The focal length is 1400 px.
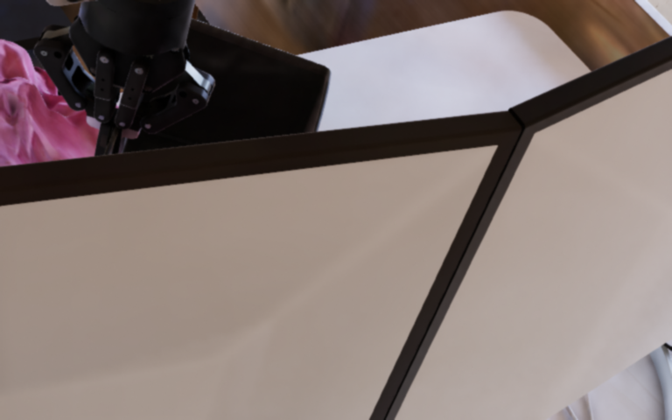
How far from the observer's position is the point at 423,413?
848 mm

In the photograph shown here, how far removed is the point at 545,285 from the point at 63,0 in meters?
0.342

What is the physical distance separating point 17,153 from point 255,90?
22.7 cm

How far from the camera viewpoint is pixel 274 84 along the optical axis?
3.755ft

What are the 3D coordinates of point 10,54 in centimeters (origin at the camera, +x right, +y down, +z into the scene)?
(-30.1, -14.4, 129.1)

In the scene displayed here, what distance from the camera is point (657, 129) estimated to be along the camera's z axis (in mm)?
734

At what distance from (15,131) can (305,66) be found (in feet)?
0.926

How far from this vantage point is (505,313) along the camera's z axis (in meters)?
0.792

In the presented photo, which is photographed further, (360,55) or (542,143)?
(360,55)

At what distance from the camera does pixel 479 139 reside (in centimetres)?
64.1

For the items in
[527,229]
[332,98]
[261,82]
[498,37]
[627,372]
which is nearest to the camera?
[527,229]

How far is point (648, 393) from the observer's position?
4.249 feet

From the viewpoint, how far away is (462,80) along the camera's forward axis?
5.106 ft

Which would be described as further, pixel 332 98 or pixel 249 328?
pixel 332 98

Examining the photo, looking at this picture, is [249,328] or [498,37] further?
[498,37]

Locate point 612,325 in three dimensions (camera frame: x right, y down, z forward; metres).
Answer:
(0.175, 0.073, 0.881)

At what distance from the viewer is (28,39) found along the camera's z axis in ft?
5.460

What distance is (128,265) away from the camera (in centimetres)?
59.5

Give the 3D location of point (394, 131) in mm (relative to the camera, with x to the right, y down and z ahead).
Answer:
(26, -35, 624)

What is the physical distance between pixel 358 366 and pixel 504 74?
0.884 metres

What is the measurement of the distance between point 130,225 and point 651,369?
83.8 cm

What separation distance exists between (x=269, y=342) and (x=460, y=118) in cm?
13.9

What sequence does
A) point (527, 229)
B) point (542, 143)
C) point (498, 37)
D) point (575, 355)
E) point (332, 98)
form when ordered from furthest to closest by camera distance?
point (498, 37), point (332, 98), point (575, 355), point (527, 229), point (542, 143)
